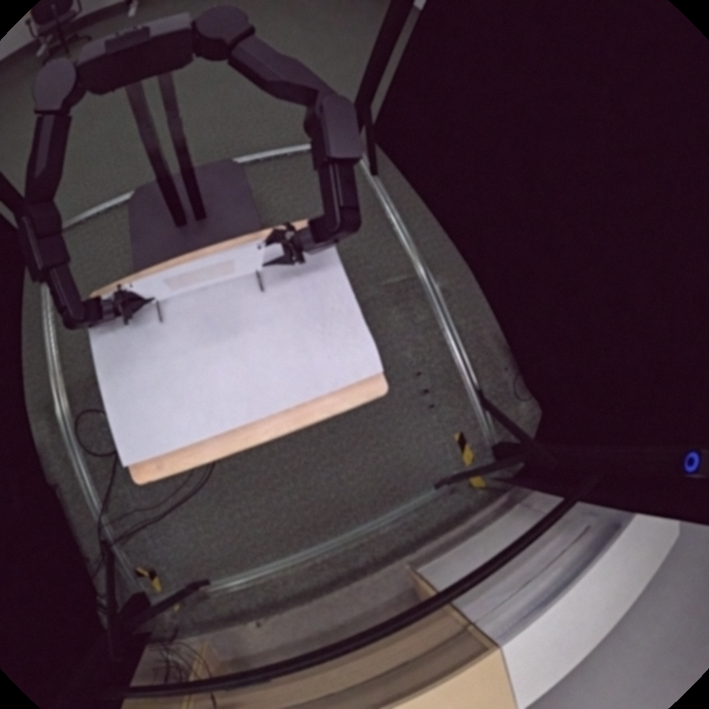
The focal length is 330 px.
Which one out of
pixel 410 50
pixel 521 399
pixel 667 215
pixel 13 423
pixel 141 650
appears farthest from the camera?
pixel 521 399

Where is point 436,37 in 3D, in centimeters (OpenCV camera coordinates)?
(38.3, -147.9, 97.6)

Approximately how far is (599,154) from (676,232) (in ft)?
1.226

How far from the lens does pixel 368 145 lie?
1.642 metres

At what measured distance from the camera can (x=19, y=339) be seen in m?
1.105

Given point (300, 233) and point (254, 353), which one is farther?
point (254, 353)

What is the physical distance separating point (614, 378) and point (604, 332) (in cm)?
21.8

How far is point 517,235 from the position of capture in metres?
1.348

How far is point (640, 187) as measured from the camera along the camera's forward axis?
663 mm

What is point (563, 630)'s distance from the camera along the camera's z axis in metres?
0.756

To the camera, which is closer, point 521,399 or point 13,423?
point 13,423

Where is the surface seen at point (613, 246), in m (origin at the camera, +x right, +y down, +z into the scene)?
(0.931, -0.389, 0.867)

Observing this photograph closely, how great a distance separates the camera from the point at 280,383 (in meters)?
0.857

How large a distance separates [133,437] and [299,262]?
2.130 feet

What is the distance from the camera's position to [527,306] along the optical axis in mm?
1496

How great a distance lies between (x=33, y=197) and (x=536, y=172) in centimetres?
166.2

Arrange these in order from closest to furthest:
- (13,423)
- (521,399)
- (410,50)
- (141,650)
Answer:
(141,650) < (13,423) < (410,50) < (521,399)

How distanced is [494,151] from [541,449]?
1329mm

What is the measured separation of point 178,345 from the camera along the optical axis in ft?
2.645

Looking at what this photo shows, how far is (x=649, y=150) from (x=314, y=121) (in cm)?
98.4

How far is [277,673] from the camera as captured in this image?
613mm

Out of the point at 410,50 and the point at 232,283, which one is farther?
the point at 410,50

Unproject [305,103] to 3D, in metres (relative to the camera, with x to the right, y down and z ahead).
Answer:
(-0.116, -0.597, 0.611)
